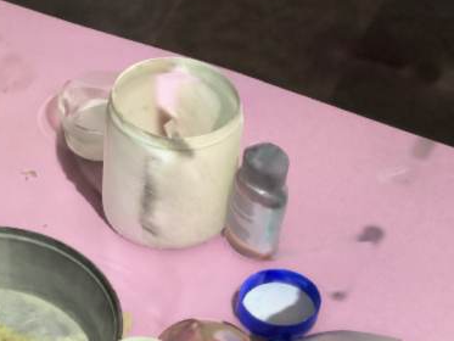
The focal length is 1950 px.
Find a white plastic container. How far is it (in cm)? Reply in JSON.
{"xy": [181, 124], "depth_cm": 182.3}
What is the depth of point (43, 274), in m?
1.71
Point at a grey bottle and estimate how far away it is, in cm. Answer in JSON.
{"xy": [262, 238], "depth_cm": 175.1}
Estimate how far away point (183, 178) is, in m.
1.72
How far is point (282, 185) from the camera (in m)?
1.73
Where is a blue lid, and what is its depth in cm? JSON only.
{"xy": [281, 305], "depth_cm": 172.2}
